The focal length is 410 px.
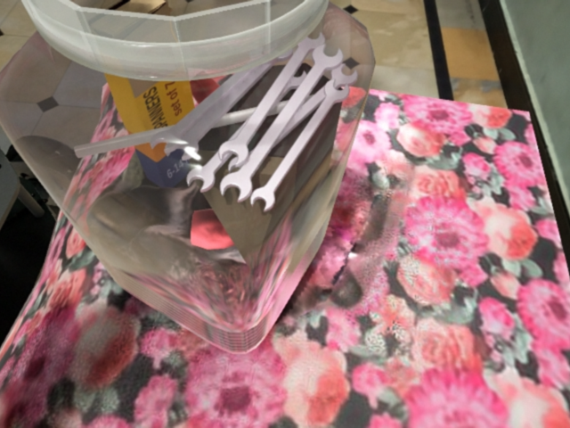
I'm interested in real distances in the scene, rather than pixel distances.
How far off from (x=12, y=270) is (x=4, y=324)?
0.107 metres

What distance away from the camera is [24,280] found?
792 mm

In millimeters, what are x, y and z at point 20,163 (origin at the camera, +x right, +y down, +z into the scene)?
(-582, -110, 901)

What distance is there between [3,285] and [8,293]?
0.022 metres

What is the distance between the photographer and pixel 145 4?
0.616ft

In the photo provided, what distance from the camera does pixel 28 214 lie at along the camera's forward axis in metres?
0.868

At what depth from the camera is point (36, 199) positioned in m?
0.889

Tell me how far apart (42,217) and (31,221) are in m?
0.022

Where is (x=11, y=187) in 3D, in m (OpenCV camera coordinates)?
(-0.479, -0.046, 0.715)

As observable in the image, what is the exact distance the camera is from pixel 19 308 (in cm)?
76.3

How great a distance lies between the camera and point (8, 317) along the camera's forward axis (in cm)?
75.3

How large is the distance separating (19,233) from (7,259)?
60 millimetres

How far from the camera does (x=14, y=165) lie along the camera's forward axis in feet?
2.981

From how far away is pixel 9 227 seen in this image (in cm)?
85.0
